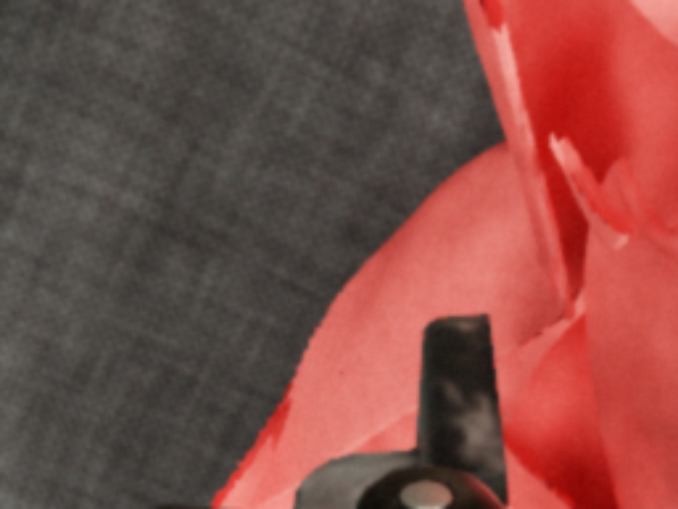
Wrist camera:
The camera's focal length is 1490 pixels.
| shallower of the spot at 309,378 and the spot at 592,106 | the spot at 592,106 |
| farther object (the spot at 608,17 | the spot at 91,104) | the spot at 91,104 |
| Euclidean the spot at 309,378–the spot at 592,106 | 8.2 centimetres |
| distance from camera to the spot at 114,251 | 27.1 centimetres |
| the spot at 207,122 camera depth | 26.0 centimetres |
| depth of the spot at 402,436 | 24.4 centimetres |
